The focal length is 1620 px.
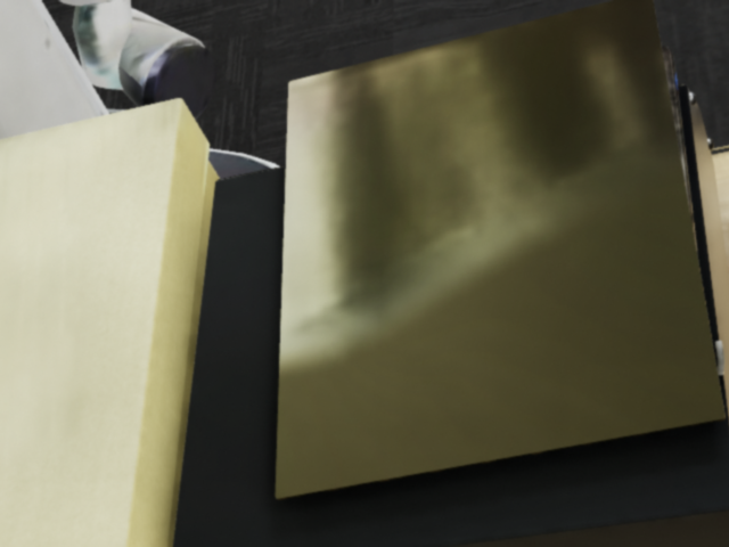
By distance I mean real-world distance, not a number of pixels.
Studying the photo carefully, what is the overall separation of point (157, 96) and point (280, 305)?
877 millimetres

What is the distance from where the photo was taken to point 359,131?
103.7 cm

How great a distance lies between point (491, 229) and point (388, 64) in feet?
0.558

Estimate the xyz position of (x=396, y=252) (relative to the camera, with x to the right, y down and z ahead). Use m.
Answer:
(0.019, -0.013, 0.966)

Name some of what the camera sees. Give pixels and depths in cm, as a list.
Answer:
- foam block (82, 266): 106.8 cm
- glossy metal sheet (418, 243): 96.4 cm

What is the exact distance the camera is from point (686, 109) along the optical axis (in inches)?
38.62

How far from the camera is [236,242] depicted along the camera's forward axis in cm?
103.8

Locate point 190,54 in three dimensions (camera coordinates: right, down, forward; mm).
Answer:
(-197, -249, 1834)

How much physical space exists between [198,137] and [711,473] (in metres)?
0.483

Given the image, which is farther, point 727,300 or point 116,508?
point 727,300

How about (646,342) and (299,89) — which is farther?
(299,89)

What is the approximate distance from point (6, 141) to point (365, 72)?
11.13 inches

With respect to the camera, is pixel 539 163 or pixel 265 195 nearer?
pixel 539 163

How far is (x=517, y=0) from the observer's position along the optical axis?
2.591 meters

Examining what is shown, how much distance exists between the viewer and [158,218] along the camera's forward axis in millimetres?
1072

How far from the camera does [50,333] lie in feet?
3.414

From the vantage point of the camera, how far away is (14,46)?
1.377 metres

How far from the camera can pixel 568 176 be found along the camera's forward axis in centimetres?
95.8
